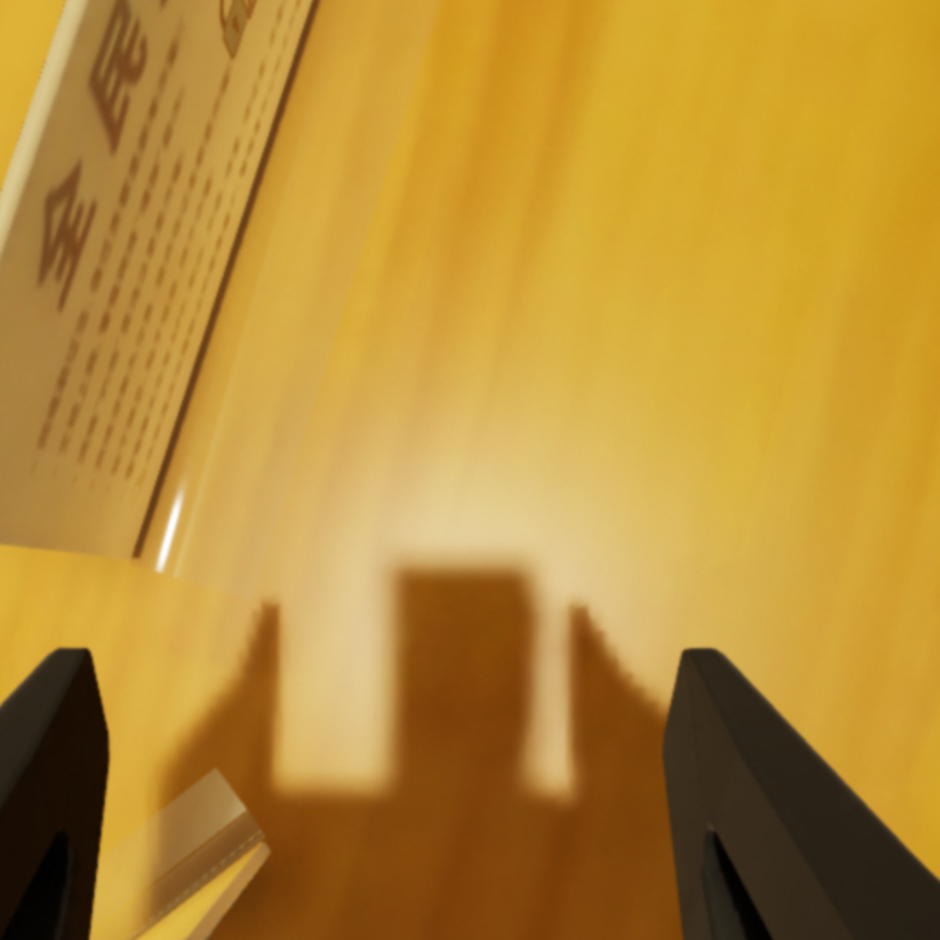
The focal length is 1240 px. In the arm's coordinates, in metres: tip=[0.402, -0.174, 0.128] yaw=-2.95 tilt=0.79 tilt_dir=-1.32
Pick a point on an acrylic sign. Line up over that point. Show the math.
Acrylic sign: pixel (248, 196)
Spot straight below the gripper: (427, 643)
Offset right in the picture ≈ -0.034 m
Offset up in the picture ≈ 0.086 m
Picture right, in the arm's axes = (cos(yaw), sin(yaw)) = (cos(-2.95), sin(-2.95)) = (-0.982, -0.190)
Picture up, in the arm's axes = (-sin(yaw), cos(yaw)) = (0.190, -0.982)
Move = offset right × picture right + offset up × picture up = -0.034 × (-0.982, -0.190) + 0.086 × (0.190, -0.982) = (0.050, -0.078) m
Target = tip + move = (0.402, -0.174) + (0.050, -0.078) = (0.452, -0.252) m
Length of the move = √(0.050² + (-0.078)²) = 0.093 m
Lined up before moving (within 0.02 m)? 0.093 ≥ 0.02, so no
